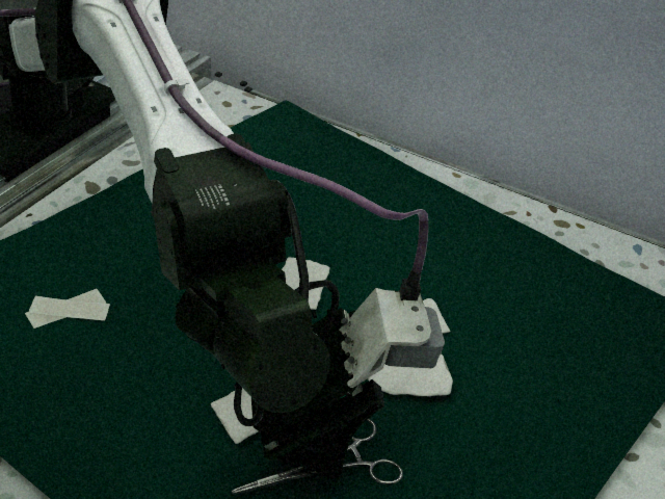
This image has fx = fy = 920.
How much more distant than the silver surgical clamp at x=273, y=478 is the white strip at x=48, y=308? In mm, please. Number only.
126
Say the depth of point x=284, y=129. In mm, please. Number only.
1167
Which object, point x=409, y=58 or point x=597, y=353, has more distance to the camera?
point x=409, y=58
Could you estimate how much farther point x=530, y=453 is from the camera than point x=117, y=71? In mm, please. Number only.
134
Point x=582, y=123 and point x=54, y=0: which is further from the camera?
point x=582, y=123
